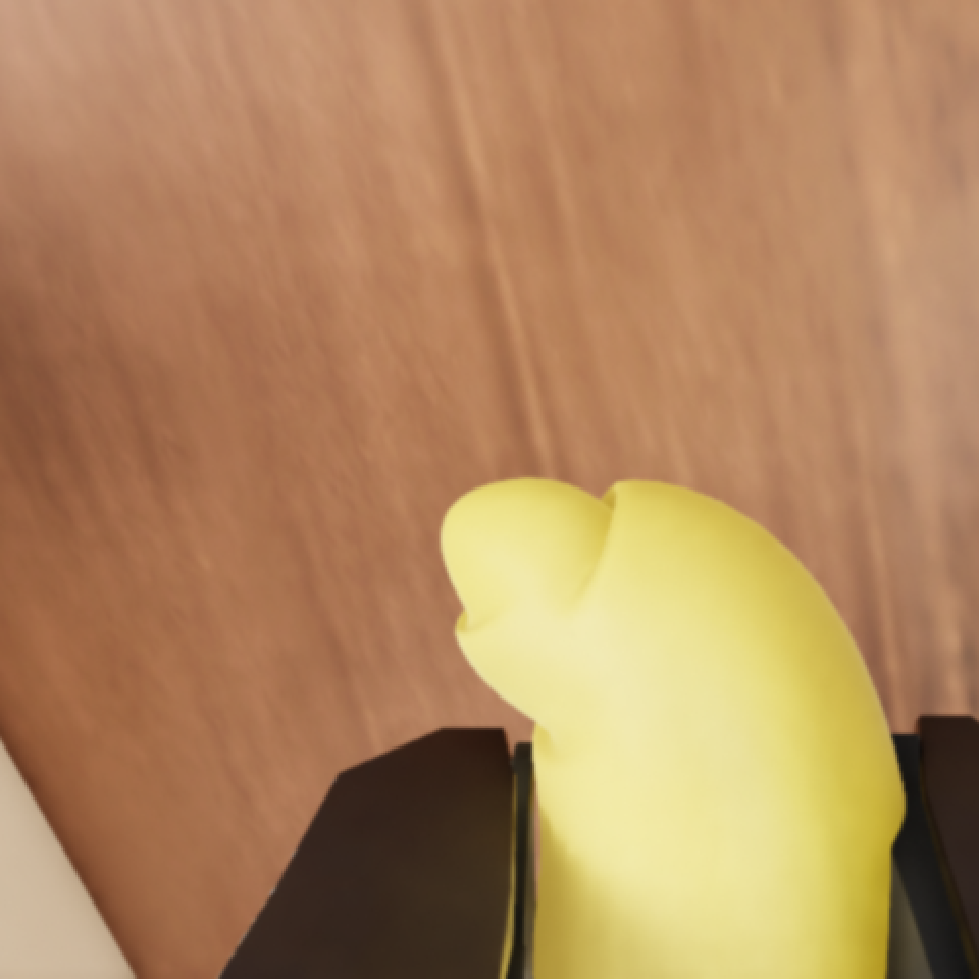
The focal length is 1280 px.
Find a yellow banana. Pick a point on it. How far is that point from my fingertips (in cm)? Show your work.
Where the fingertips would meet: at (693, 848), depth ≈ 8.9 cm
Yellow banana: at (690, 723), depth ≈ 6.7 cm
Forward = object depth - fingertip depth = 6.7 - 8.9 = -2.2 cm
Right of the fingertips ≈ -0.2 cm
Down from the fingertips ≈ -1.3 cm
Total distance = √(forward² + right² + down²) = √((-2.2)² + (-0.2)² + (-1.3)²) = 2.6 cm
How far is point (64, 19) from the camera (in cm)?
12.4
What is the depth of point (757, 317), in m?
0.14
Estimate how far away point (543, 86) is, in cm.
12.6
